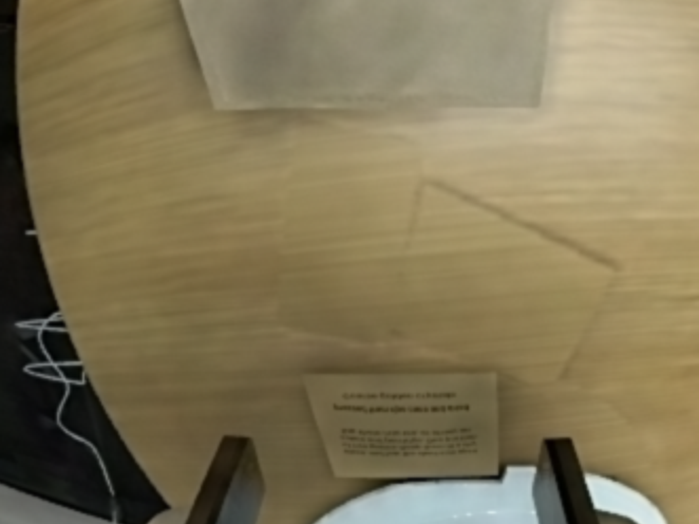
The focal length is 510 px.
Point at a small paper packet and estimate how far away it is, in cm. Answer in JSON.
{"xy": [440, 432], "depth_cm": 16.7}
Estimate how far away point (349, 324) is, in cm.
15.3
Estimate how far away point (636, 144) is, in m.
0.13
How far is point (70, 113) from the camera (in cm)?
12.0
